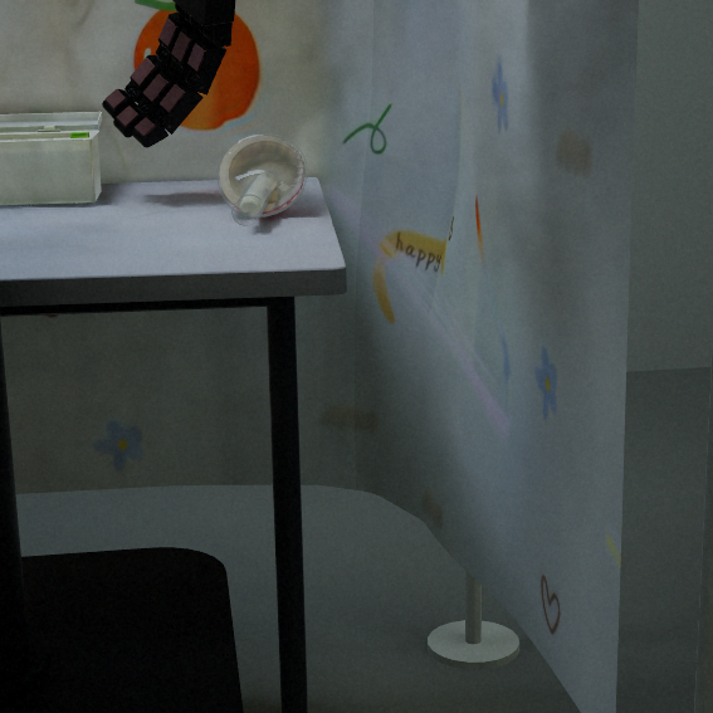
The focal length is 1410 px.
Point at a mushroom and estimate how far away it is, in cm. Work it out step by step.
Location: (252, 170)
Edges: (221, 194), (302, 154)
Size in pixels = √((302 - 221)² + (194 - 154)²) = 90 px
Physical size ≈ 9.9 cm
Distance = focal length × physical size / size in pixels = 1410 × 9.9 / 90 = 155.1 cm
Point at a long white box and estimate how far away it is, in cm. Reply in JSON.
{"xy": [53, 164], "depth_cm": 162.7}
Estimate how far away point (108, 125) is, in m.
1.79
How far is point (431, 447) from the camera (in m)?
1.72
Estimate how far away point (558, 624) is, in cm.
137.6
